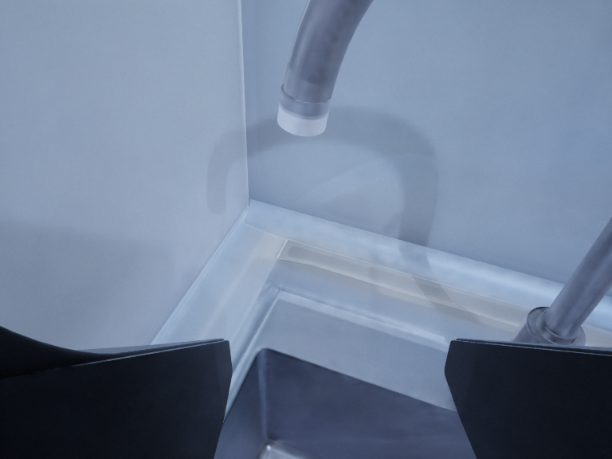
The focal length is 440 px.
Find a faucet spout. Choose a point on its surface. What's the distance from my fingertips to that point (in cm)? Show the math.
Where the fingertips would meet: pixel (339, 354), depth ≈ 11.2 cm
Faucet spout: pixel (303, 107), depth ≈ 19.1 cm
Ahead = object depth − fingertip depth = 19.1 − 11.2 = 7.9 cm
Right of the fingertips ≈ -1.0 cm
Down from the fingertips ≈ -8.5 cm
Total distance = √(ahead² + right² + down²) = √(7.9² + (-1.0)² + (-8.5)²) = 11.6 cm
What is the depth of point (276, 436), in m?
0.539
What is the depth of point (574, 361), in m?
0.061
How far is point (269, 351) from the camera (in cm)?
42.3
